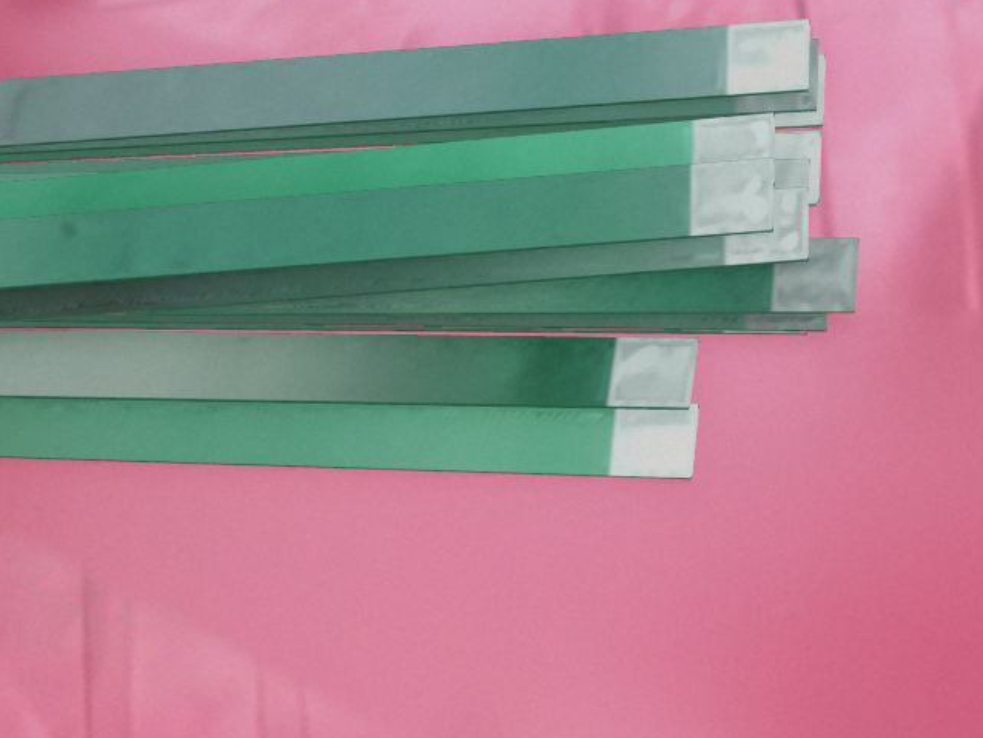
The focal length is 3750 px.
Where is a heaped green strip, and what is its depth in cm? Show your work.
Position in the image: (794, 322)
Edges: (87, 323), (826, 323)
Size in the image = 826 − 87 = 739 px
Actual size ≈ 17.2 cm
Depth = focal length × actual size ÷ size in the image = 3750 × 17.2 ÷ 739 = 87.3 cm
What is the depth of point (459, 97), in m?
0.839
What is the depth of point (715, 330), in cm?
80.8
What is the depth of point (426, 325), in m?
0.826
